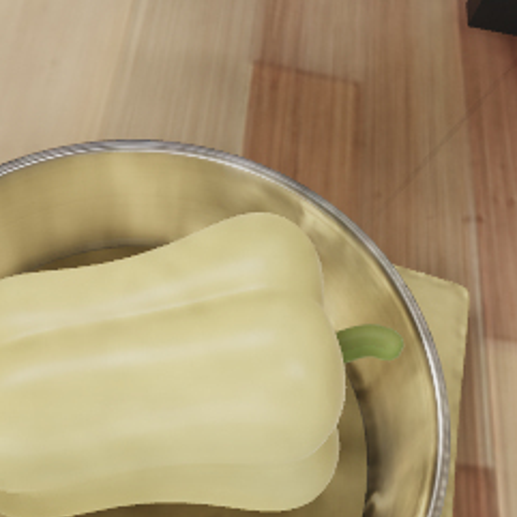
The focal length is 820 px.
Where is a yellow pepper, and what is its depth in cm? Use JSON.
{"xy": [50, 380], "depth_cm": 11.8}
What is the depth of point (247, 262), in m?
0.13
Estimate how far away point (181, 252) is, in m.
0.13
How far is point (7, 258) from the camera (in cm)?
16.2
